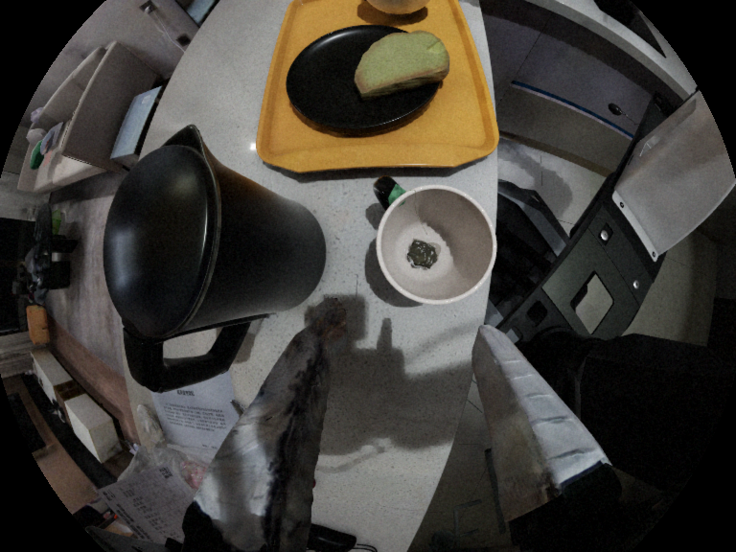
Operator: Depth of the mug at pixel (445, 249) from the viewer? Measure in cm. Number only.
Robot: 26.8
Operator: Report the depth value at the green bread slice at pixel (425, 65). Measure in cm. Number only.
Robot: 23.3
Operator: Of the black kettle at pixel (241, 237) and the black plate at pixel (330, 83), which sits deeper in the scene?
Robot: black plate
Operator: Roughly how far is the translucent plastic bag at pixel (162, 456) from the black plate at pixel (330, 83) in the actual scene? Measure in cm. Number only.
Robot: 63.9
Operator: Does point (457, 312) fall at a range of less than 60 centimetres from the camera?
Robot: Yep
Operator: depth check: point (427, 158) vs point (185, 125), which is farther
Robot: point (185, 125)
Operator: What's the spatial distance between the mug at pixel (445, 249) and the green bread slice at pixel (425, 65)? Measure in cm. Number only.
Robot: 22.2
Operator: Estimate depth: the translucent plastic bag at pixel (162, 456). Measure in cm. Number only.
Robot: 27.5
